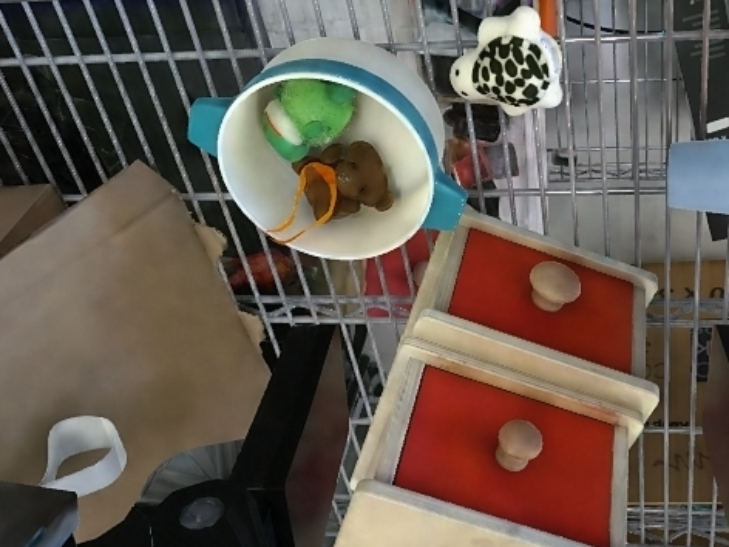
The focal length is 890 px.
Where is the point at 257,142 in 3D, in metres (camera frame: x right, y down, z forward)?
(-0.065, -0.081, 0.574)

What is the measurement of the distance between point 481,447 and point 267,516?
378 millimetres

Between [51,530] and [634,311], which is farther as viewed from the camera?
[634,311]

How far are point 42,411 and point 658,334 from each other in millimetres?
963

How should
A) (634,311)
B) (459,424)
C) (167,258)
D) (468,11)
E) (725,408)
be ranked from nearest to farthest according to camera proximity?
(725,408) → (459,424) → (634,311) → (167,258) → (468,11)

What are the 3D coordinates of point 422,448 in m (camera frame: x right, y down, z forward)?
(0.031, 0.092, 0.470)

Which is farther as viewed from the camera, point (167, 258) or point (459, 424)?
point (167, 258)

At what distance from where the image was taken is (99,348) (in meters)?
0.624

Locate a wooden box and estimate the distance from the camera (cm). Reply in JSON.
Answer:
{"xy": [566, 292], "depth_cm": 52.4}

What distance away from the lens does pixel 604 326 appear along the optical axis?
540 millimetres

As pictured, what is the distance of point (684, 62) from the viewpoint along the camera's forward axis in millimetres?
956

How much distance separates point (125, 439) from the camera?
0.656 metres

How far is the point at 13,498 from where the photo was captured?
106mm

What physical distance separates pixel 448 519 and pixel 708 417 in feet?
1.019

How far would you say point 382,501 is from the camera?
1.426ft

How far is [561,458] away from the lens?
1.585 ft

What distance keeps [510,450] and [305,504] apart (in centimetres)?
35.2

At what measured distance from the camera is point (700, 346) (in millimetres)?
1277
